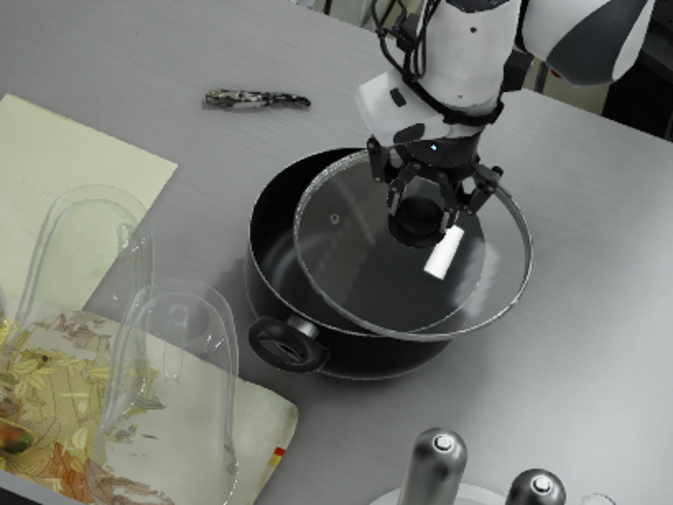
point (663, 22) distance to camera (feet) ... 8.3
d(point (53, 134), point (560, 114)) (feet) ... 1.9
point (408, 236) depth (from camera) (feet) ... 7.1
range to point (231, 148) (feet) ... 7.8
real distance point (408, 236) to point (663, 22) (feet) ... 1.8
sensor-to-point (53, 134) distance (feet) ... 7.7
